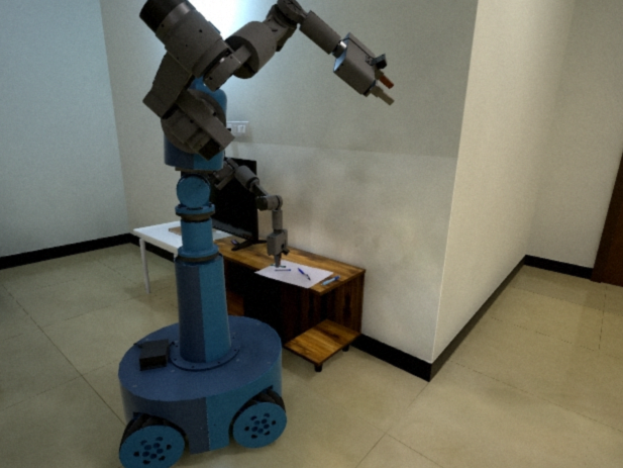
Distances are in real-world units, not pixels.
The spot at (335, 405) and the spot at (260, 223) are 1.13 metres apart.
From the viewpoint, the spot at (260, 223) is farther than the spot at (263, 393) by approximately 0.93 metres.
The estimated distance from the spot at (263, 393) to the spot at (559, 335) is 1.74 metres.
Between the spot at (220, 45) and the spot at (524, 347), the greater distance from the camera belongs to the spot at (524, 347).
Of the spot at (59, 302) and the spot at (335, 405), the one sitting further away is the spot at (59, 302).
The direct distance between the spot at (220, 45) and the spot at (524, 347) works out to 2.03 metres.
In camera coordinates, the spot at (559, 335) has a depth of 1.97 metres.
